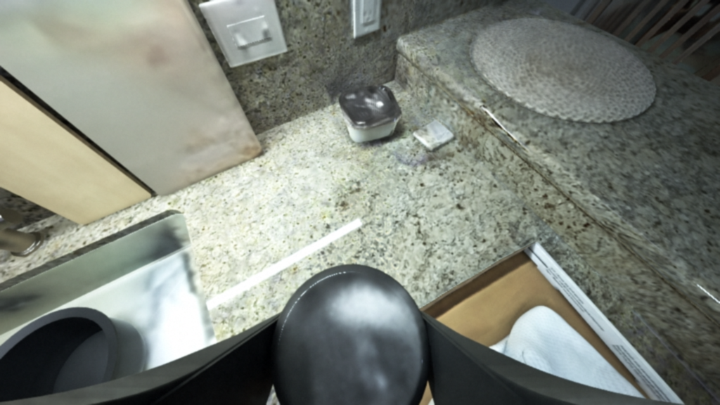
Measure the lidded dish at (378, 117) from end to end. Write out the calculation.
Real span ≈ 13.5 cm
Edge pixels: (343, 117), (399, 107)
Span in pixels = √((399 − 343)² + (117 − 107)²) = 57 px
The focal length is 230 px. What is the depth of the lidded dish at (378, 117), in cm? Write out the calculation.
Depth = focal length × real span / span in pixels = 230 × 13.5 / 57 = 54.5 cm
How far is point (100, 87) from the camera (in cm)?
33.5
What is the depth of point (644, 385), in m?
0.334
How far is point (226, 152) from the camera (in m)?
0.497
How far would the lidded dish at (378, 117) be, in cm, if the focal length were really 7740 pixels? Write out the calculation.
Depth = focal length × real span / span in pixels = 7740 × 13.5 / 57 = 1833.2 cm
